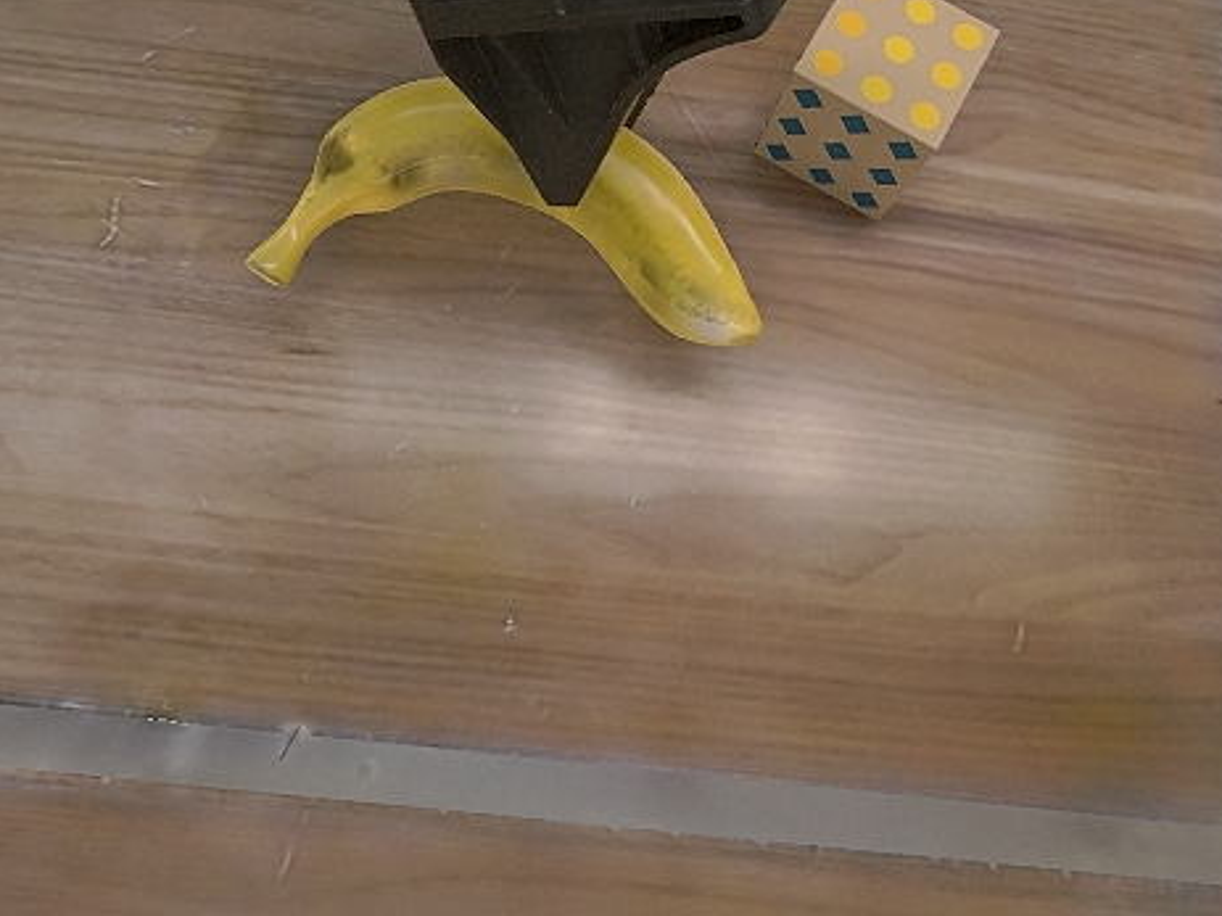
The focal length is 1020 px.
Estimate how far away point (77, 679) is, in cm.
32.4
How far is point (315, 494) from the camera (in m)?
0.347
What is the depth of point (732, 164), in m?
0.397
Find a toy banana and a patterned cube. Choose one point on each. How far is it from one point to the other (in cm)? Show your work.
Toy banana: at (381, 162), depth ~ 33.2 cm
Patterned cube: at (872, 75), depth ~ 34.7 cm
Difference in the image plane ~ 16.8 cm
Depth difference = 34.7 - 33.2 = 1.5 cm
Straight-line distance = sqrt(difference in the image plane**2 + depth difference**2) = sqrt(16.8**2 + 1.5**2) = 16.9 cm
